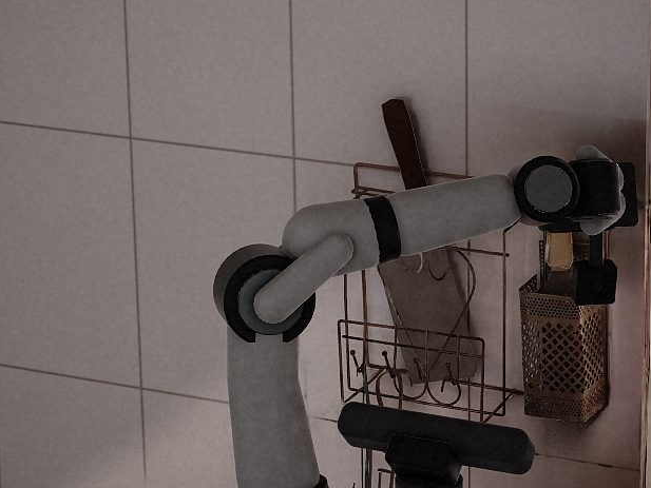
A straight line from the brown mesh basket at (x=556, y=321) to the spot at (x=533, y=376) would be 7 cm long.
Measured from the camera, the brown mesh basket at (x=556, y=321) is 286 cm away.
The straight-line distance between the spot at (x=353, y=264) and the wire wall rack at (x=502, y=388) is 41 cm.
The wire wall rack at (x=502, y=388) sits 291 cm from the camera.
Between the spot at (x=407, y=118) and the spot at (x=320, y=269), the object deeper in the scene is the spot at (x=407, y=118).
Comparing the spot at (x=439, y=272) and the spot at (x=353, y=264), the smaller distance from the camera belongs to the spot at (x=353, y=264).
